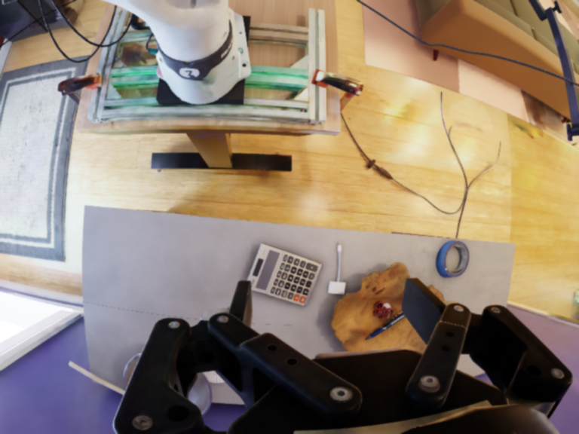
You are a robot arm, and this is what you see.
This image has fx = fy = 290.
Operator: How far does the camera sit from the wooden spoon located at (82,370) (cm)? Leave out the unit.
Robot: 45.8
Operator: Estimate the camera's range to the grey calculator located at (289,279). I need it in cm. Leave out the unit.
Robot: 59.7
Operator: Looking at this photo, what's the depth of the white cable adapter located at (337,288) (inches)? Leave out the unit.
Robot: 24.6
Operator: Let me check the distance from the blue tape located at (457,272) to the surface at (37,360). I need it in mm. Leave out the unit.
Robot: 1239
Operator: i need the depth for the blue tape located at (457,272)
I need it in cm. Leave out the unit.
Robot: 66.8
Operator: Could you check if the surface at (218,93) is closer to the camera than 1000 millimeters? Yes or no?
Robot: yes
